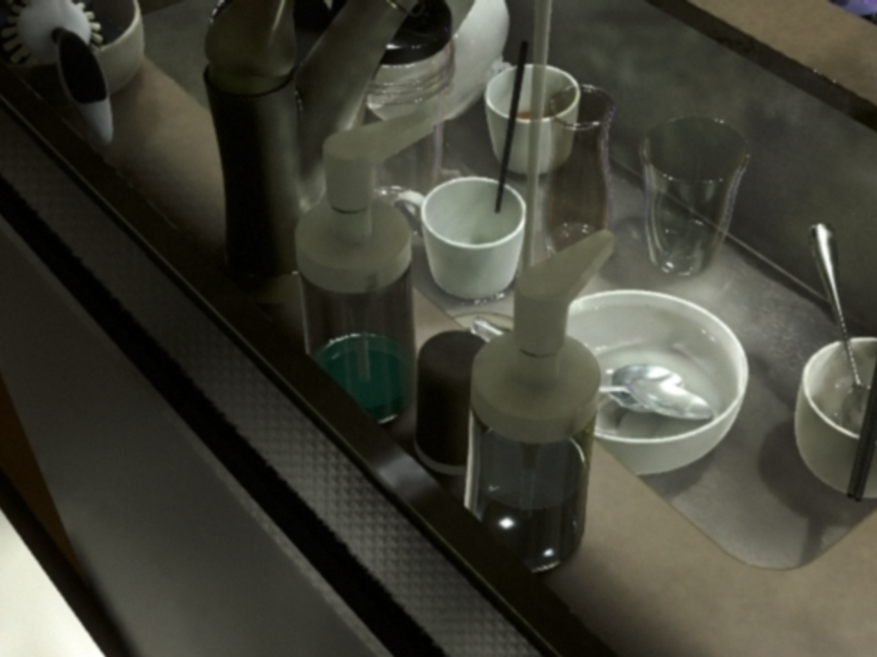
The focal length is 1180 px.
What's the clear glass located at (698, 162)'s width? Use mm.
75 mm

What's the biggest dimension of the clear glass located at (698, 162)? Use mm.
131 mm

